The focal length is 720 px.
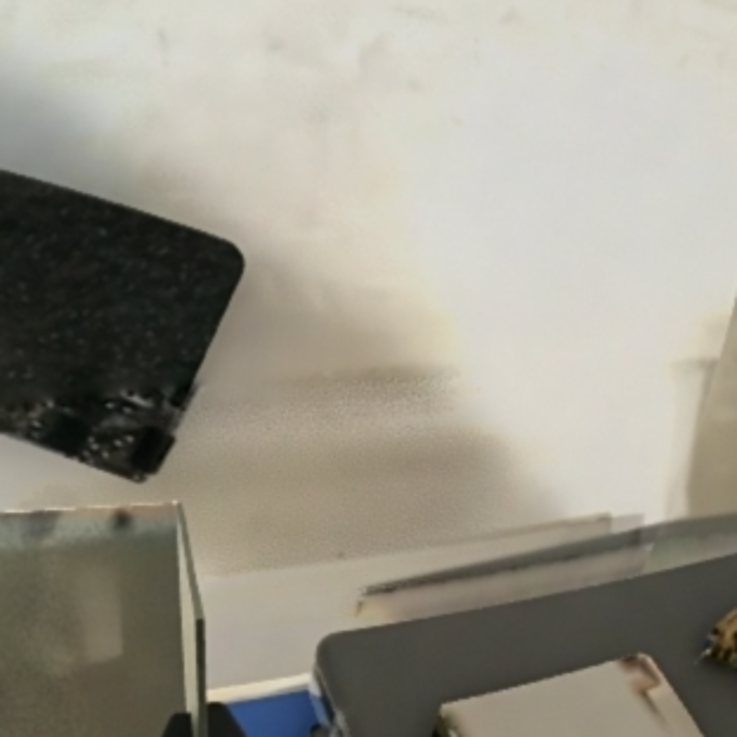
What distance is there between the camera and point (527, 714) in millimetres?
238

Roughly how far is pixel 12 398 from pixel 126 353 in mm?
75

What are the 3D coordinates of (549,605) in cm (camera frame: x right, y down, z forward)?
(9.0, 10.8, 32.7)

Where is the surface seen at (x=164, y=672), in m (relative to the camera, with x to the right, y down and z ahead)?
(-0.042, 0.065, 0.139)

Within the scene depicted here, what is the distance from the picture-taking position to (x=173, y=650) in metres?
0.14

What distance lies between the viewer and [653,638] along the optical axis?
31.3 centimetres

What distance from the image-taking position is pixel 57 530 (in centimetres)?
13.4

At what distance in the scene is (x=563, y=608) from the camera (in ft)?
1.07

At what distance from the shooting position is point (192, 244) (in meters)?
0.40

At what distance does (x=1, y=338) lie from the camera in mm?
376

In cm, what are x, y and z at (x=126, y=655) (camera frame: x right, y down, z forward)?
(-5.0, 6.0, 13.7)

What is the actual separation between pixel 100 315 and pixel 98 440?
85mm

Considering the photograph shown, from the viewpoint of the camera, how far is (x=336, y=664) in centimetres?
27.9

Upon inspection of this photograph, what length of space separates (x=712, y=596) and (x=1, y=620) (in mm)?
347

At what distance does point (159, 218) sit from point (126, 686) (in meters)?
0.31

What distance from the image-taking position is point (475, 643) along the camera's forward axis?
0.30m

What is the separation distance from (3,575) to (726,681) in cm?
31.2
